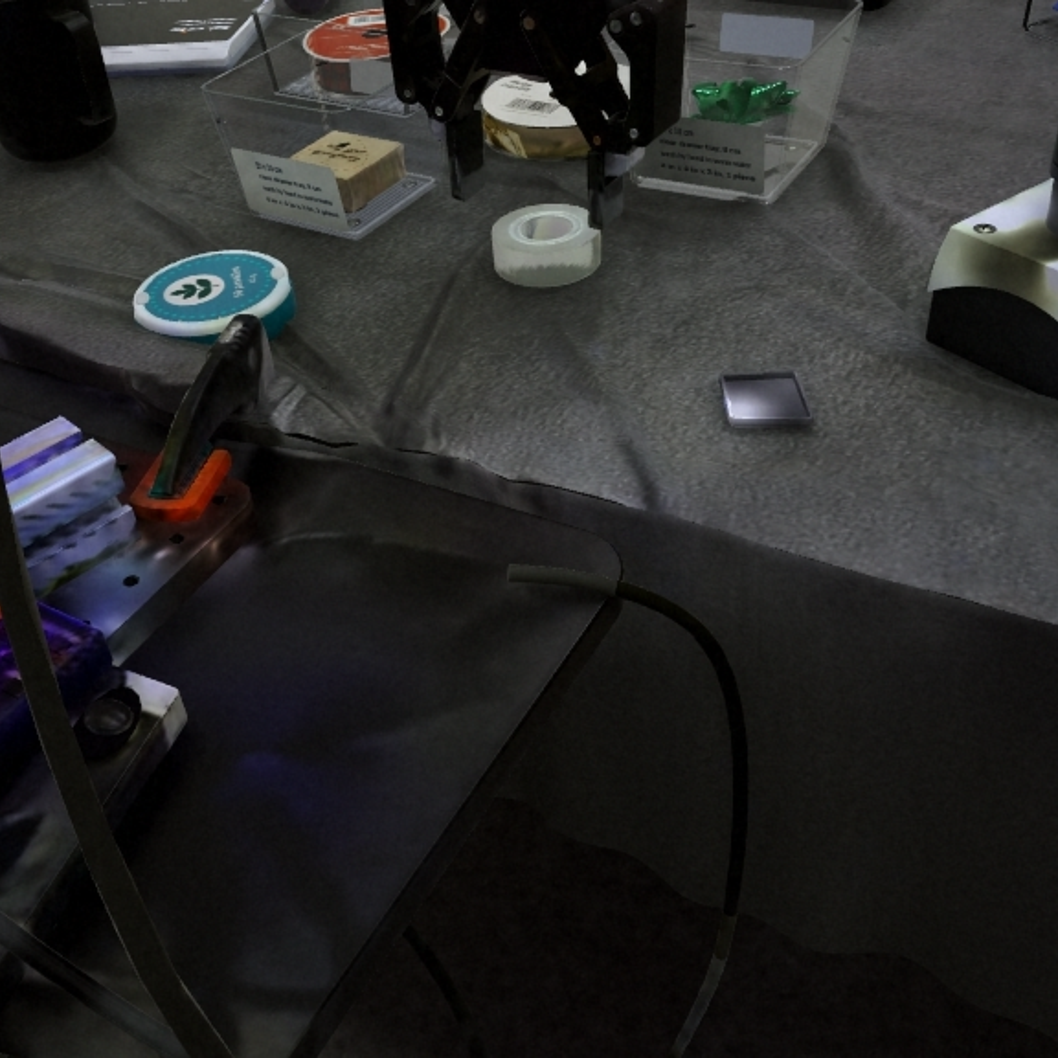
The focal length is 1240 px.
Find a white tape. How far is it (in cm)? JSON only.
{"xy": [542, 232], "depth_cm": 62.5}
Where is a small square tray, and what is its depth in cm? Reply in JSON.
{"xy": [768, 410], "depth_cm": 49.9}
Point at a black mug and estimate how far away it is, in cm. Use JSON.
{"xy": [32, 70], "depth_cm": 75.1}
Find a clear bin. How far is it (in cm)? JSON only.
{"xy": [289, 144], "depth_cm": 63.4}
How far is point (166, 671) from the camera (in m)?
0.428
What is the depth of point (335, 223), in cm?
65.6
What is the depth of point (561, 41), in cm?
52.8
